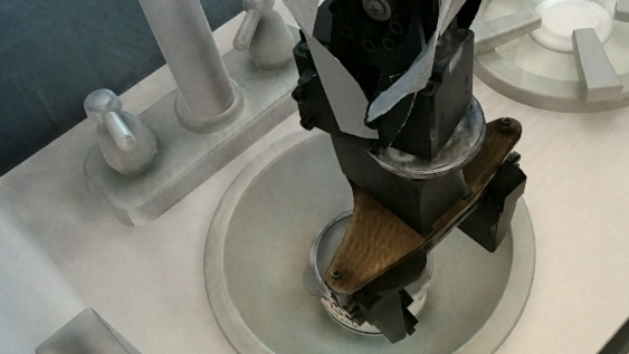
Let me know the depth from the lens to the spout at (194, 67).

218 mm

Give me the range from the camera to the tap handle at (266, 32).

347 mm

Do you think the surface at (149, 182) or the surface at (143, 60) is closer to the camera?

The surface at (149, 182)

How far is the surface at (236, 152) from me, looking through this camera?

352 mm

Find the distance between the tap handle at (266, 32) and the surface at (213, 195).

94 mm

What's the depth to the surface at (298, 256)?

363 mm

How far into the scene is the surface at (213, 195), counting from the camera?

340 mm

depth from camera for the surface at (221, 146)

343 mm

